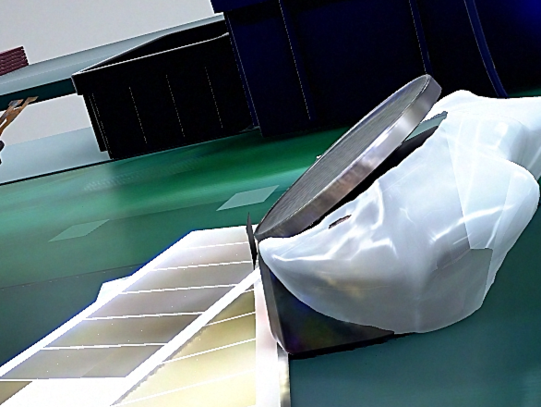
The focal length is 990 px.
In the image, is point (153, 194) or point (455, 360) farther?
point (153, 194)

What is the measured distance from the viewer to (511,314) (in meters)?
0.43

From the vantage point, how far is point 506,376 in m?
0.38

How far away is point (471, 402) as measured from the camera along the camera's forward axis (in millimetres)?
363

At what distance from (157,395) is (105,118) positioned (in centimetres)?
67.1

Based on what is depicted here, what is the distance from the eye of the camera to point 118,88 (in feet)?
3.47

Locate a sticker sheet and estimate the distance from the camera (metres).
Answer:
(155, 299), 0.555 metres

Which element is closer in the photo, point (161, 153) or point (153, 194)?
point (153, 194)

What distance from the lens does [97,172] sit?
1.04 metres

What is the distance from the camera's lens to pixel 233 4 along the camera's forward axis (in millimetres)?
921

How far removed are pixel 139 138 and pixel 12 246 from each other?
293mm

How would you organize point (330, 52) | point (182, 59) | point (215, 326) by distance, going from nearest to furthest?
point (215, 326), point (330, 52), point (182, 59)

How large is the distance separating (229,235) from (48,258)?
0.17 m

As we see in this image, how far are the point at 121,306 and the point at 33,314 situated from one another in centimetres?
8.1

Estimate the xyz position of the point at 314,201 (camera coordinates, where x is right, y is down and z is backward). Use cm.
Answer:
(1.9, -0.1, -42.1)

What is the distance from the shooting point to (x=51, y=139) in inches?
55.01

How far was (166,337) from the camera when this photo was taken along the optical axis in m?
0.49

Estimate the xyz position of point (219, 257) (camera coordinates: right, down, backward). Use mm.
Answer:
(-31, 33, -600)
